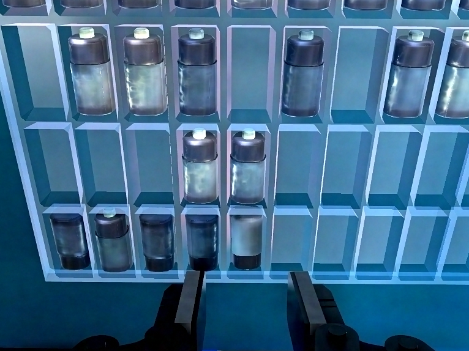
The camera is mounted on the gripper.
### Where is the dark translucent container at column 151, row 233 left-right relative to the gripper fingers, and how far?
3.5 centimetres left

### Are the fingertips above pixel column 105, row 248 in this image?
no

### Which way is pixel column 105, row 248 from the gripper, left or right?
left

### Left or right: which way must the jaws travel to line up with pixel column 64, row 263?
left

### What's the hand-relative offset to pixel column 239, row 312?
0.2 centimetres left; 2.4 centimetres down; 3.2 centimetres forward

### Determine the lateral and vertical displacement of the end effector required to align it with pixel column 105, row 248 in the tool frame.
5.3 centimetres left; 1.7 centimetres up

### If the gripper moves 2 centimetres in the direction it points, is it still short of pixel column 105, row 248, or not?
no

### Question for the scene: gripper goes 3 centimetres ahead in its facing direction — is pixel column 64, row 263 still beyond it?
no

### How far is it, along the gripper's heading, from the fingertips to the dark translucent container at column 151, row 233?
approximately 0.7 centimetres

